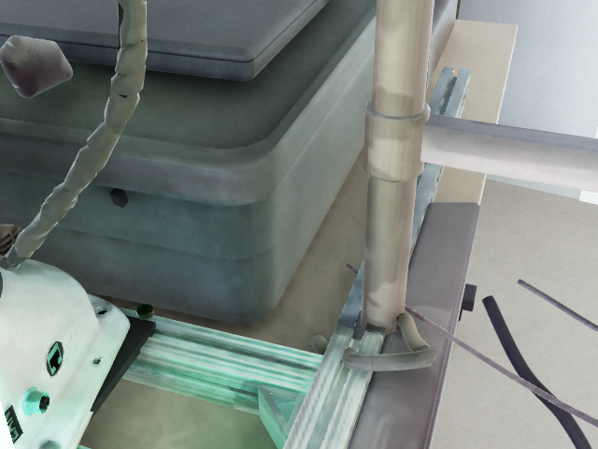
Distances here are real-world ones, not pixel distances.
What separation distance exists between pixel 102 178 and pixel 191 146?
2.55 inches

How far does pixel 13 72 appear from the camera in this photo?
469 millimetres

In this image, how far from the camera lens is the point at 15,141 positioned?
0.466 metres

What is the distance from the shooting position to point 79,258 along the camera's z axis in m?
0.580

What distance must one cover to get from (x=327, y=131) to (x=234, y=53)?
0.124 m

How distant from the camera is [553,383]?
1467 mm

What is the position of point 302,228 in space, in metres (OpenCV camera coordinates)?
(0.003, 0.004, 0.617)

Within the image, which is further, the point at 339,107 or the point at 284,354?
the point at 339,107

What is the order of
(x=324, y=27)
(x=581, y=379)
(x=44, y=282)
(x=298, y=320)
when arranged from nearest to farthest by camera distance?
(x=44, y=282) → (x=298, y=320) → (x=324, y=27) → (x=581, y=379)

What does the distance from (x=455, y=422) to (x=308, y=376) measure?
99.2cm

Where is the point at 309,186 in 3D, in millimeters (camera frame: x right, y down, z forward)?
(9, -33, 593)

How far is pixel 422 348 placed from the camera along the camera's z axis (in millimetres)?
490

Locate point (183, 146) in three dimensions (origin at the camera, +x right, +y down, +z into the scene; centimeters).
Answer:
(-7.6, -5.1, 44.8)

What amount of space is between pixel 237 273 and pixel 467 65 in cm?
68.2

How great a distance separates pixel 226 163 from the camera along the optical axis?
1.409 feet

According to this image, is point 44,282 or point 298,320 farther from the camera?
point 298,320

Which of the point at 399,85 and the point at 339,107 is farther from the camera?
the point at 339,107

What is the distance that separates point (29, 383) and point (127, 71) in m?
0.246

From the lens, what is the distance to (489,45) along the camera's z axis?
1136 mm

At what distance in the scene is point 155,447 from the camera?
492mm

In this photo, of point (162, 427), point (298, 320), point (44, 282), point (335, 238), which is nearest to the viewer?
point (44, 282)

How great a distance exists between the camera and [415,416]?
0.471m

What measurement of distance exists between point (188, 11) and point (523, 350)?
4.037 feet
